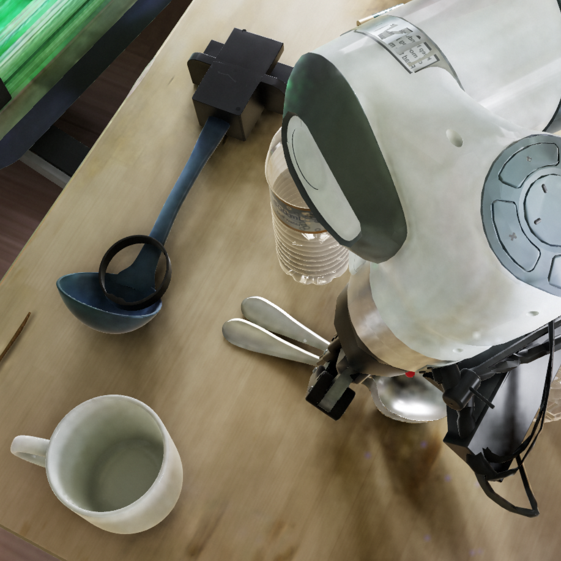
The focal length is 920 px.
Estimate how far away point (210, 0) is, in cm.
91.1
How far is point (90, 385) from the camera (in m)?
0.741
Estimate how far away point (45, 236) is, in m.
0.802
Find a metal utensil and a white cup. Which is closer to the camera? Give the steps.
Metal utensil: pixel (252, 341), depth ≈ 74.9 cm
White cup: pixel (82, 459), depth ≈ 68.0 cm
Depths: 68.0 < 74.9
Closer to the camera: white cup
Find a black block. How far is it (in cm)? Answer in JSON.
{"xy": [227, 97], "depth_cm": 80.5}
